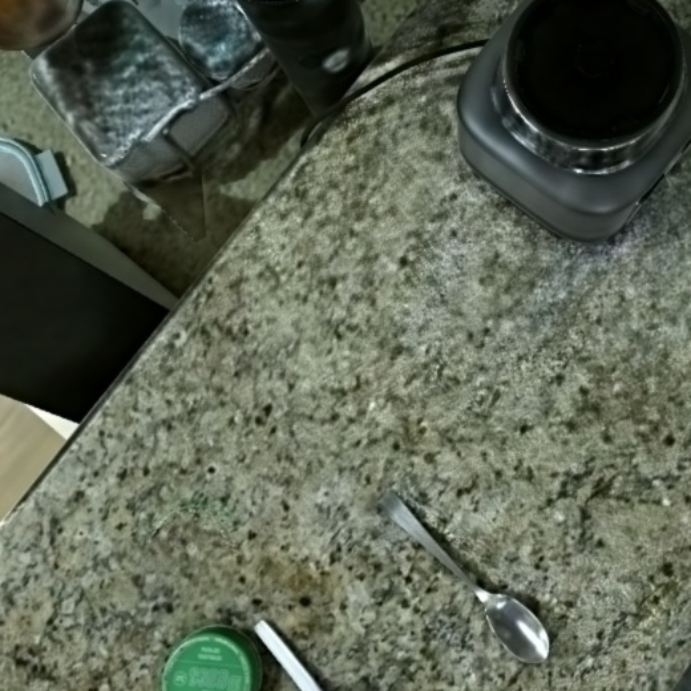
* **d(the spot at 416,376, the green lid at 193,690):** 29 centimetres.
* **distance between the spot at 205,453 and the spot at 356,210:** 23 centimetres.
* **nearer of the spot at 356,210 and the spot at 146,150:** The spot at 356,210.
